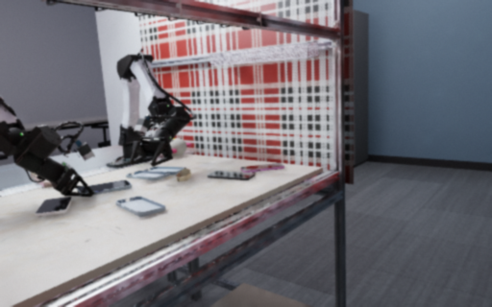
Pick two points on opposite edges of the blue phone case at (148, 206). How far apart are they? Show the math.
True size ≈ 12.0 cm
Opposite edges: (119, 206), (165, 206)
Size in pixels = 165 - 119 = 46 px
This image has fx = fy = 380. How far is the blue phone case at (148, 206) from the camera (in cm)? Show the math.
Depth = focal length × true size / size in pixels = 380 × 12.0 / 46 = 99.1 cm
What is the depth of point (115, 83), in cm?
209.4
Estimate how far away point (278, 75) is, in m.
1.459
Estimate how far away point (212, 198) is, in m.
1.036
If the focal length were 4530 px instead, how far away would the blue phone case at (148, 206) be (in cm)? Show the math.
Depth = focal length × true size / size in pixels = 4530 × 12.0 / 46 = 1181.7 cm
